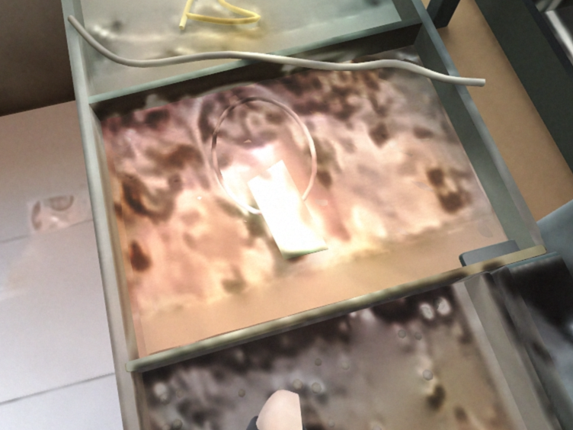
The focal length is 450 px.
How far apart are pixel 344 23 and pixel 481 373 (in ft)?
0.521

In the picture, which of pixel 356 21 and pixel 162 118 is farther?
pixel 356 21

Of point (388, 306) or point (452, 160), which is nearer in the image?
point (388, 306)

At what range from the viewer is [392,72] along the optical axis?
0.203 metres

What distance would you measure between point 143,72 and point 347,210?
11.1 centimetres

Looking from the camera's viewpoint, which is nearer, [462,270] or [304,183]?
[462,270]

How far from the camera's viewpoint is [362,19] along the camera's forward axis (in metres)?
0.214

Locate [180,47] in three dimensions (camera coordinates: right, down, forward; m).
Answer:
(-0.049, -0.078, 0.206)

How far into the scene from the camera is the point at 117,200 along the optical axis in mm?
179

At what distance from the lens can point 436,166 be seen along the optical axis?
18.7 centimetres

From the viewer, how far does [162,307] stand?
0.165 m

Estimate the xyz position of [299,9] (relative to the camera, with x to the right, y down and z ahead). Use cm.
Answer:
(0.6, -9.8, 21.5)

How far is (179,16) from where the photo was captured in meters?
0.212

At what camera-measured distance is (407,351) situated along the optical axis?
6.39 inches

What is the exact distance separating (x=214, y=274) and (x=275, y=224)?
1.18 inches

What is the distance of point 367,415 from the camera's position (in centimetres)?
15.5

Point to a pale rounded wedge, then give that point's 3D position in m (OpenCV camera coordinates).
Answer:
(286, 419), at (0.000, 0.041, 0.090)
